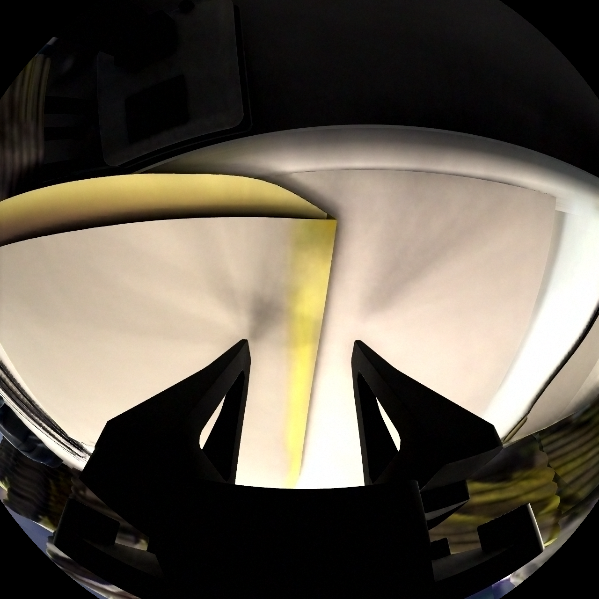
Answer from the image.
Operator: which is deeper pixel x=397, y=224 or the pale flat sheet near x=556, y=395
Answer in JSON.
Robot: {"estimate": "pale flat sheet near x=556, y=395"}
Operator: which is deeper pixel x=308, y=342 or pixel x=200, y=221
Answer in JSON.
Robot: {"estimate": "pixel x=308, y=342"}
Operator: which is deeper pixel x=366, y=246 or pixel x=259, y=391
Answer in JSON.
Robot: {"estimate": "pixel x=259, y=391"}
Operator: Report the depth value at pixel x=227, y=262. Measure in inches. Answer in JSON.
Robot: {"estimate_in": 3.9}
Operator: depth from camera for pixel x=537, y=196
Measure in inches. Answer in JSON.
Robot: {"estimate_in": 3.3}
